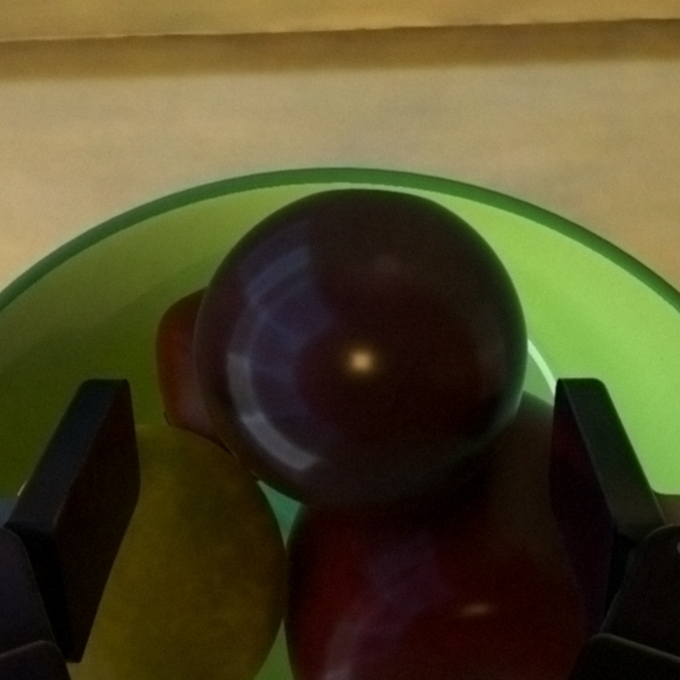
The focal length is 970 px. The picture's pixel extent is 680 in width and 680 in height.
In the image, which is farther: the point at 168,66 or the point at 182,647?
the point at 168,66

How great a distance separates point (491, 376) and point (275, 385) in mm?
32

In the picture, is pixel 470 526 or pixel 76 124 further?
pixel 76 124

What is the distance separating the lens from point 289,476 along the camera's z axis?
0.488 feet

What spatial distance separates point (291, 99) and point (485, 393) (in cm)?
9.6

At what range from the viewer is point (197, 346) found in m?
0.153

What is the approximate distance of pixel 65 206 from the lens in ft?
0.731

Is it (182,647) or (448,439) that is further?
(182,647)

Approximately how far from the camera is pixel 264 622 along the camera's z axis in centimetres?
17.8

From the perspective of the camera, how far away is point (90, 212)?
0.223m

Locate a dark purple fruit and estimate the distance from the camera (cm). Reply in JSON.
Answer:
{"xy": [417, 350], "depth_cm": 13.9}

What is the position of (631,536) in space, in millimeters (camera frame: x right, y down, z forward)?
(34, 23, 113)

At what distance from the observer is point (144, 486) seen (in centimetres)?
16.7

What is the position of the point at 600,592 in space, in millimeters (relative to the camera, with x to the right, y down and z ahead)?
(32, 31, 120)

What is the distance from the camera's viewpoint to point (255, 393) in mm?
143

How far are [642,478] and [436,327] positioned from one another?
3.6cm

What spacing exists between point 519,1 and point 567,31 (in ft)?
0.189

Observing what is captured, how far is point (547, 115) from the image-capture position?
0.209 meters
